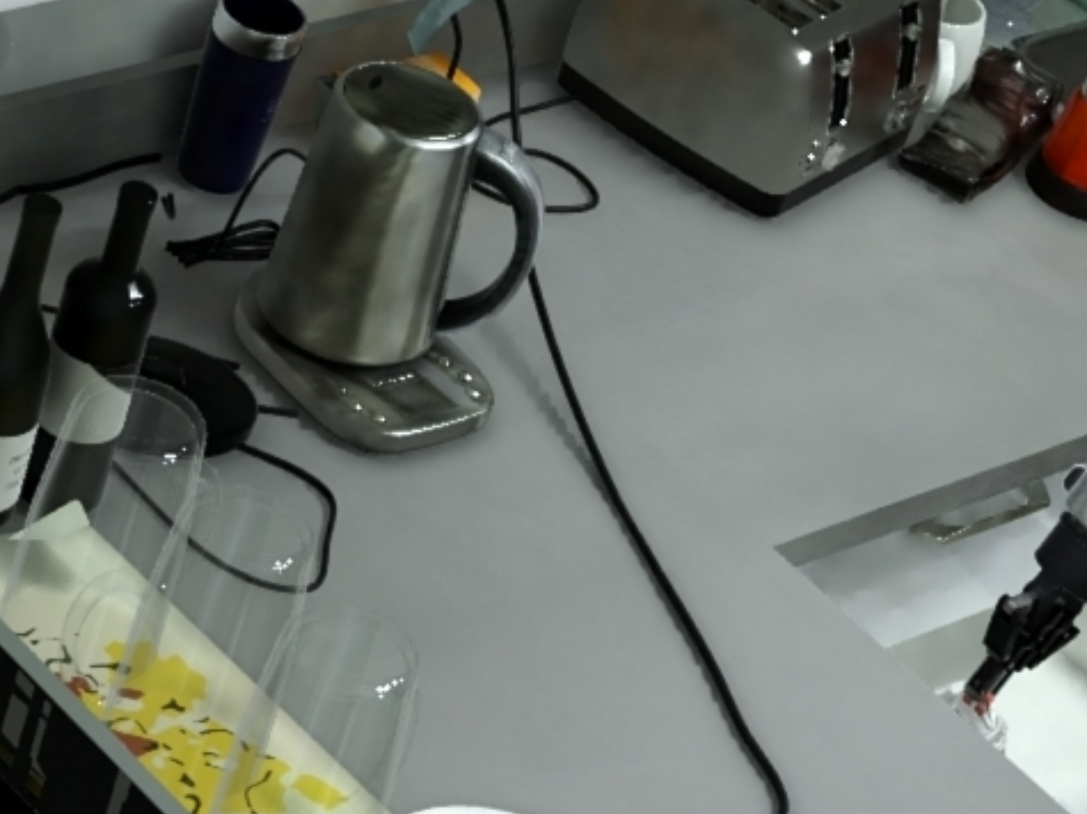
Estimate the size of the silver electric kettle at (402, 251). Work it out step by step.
Real size: about 25.6 cm
Edge pixels: (373, 367), (447, 77)
Size in the image = sqrt((447 - 373)^2 + (367 - 77)^2) = 299 px
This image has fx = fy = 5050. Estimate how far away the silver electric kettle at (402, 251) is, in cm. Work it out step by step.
Depth = focal length * real size / size in the image = 5050 * 25.6 / 299 = 432.4 cm
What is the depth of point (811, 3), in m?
4.743
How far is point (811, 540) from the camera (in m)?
4.351
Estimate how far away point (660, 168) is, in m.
4.751
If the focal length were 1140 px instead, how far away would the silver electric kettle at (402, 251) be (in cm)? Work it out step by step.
Depth = focal length * real size / size in the image = 1140 * 25.6 / 299 = 97.6 cm
